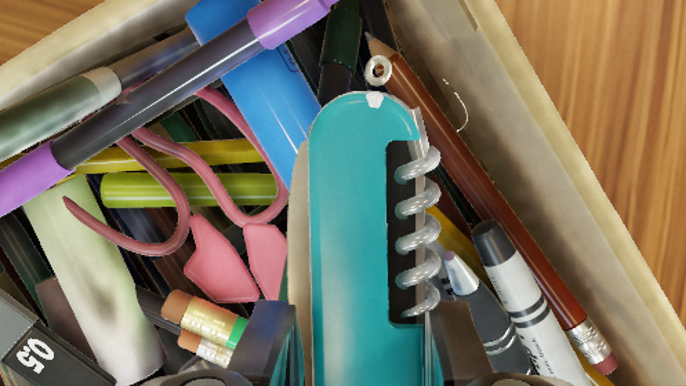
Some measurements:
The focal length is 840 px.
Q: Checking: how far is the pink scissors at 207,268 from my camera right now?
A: 22.9 cm
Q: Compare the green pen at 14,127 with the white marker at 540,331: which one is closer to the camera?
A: the green pen
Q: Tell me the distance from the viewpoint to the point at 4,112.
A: 18.4 cm
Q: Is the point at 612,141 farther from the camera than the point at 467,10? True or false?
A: true
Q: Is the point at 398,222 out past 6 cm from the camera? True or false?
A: true
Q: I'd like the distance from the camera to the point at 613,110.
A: 28.8 cm
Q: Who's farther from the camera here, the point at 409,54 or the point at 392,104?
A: the point at 409,54
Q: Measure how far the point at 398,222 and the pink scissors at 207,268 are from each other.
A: 10.4 cm
